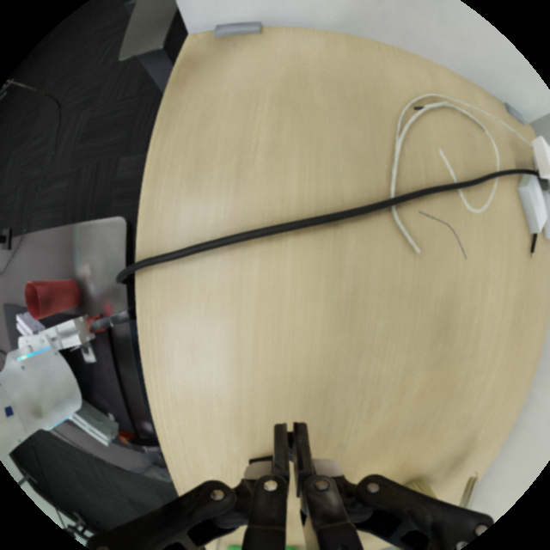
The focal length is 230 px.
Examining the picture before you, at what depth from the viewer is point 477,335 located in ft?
0.711

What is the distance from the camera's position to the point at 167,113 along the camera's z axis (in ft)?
0.664

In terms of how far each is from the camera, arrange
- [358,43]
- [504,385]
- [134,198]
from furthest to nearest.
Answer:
[134,198] → [504,385] → [358,43]

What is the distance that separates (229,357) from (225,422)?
8.9cm

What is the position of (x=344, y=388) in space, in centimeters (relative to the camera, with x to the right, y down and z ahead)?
(7.5, 12.3, 22.0)

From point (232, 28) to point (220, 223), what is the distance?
0.301m

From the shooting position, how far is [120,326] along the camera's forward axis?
1.022 ft

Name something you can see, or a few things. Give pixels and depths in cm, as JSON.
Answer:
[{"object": "black cable", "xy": [326, 217], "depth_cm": 19.2}, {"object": "white cables", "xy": [405, 131], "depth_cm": 19.8}, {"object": "red cup", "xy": [53, 298], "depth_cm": 23.6}]

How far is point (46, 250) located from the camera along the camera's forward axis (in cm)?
30.0

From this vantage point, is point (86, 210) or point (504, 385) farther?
point (86, 210)

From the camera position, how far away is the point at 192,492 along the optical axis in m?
0.050

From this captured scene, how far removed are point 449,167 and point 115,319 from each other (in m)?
0.495

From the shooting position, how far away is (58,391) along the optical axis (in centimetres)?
22.2

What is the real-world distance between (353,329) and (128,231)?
1.144 ft

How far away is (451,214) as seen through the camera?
20.8cm

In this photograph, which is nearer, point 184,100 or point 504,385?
point 184,100

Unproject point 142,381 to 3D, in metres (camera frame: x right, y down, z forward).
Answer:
(-0.235, 0.189, 0.326)

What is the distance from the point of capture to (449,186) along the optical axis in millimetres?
196
